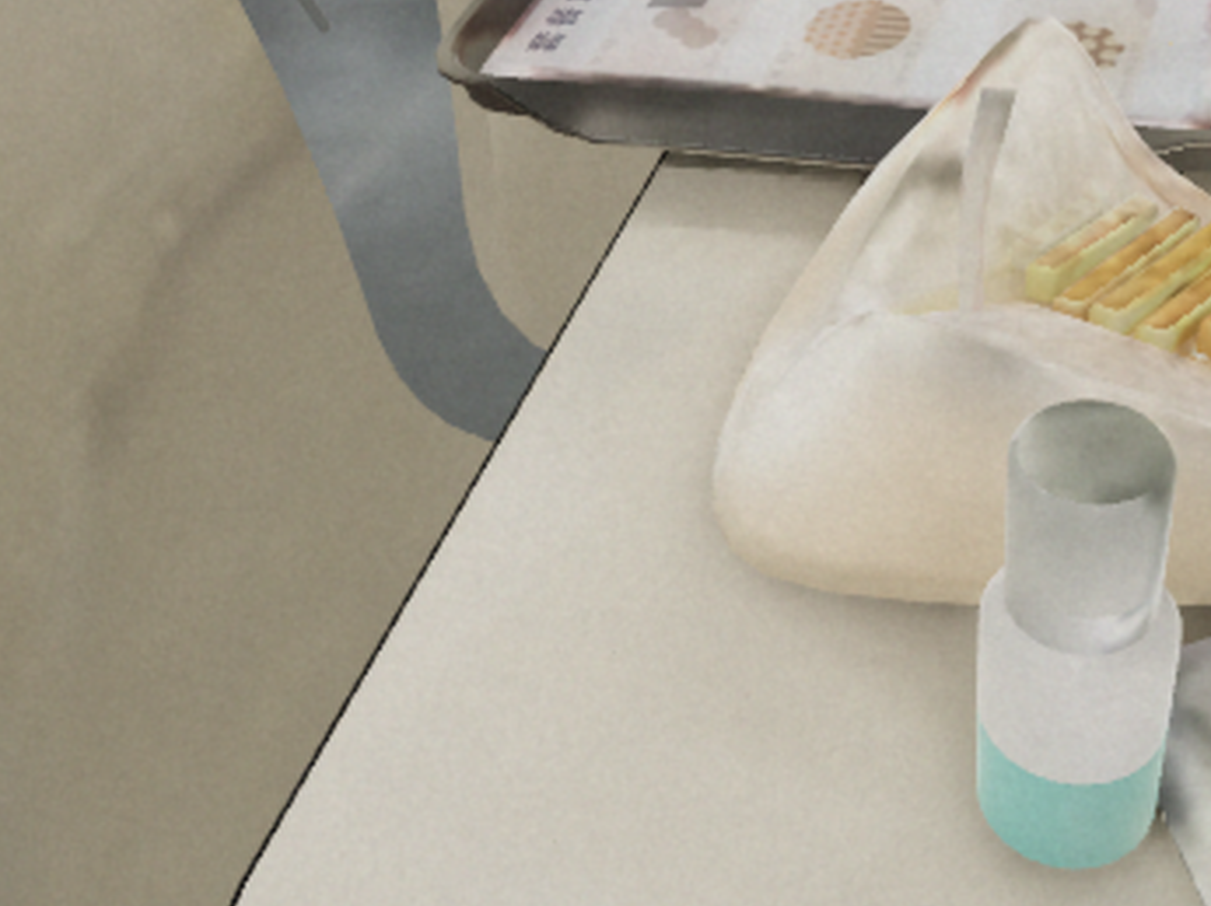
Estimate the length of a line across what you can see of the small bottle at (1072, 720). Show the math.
Real size ~ 3.5 cm
Edges: (976, 708), (1165, 733)
Size in pixels = sqrt((1165 - 976)**2 + (733 - 708)**2) = 191 px
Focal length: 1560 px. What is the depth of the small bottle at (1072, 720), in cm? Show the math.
Depth = focal length * real size / size in pixels = 1560 * 3.5 / 191 = 28.6 cm
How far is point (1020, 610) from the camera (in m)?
0.282
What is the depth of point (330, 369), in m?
0.807
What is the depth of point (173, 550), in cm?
69.6
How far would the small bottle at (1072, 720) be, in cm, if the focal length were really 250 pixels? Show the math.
Depth = focal length * real size / size in pixels = 250 * 3.5 / 191 = 4.6 cm
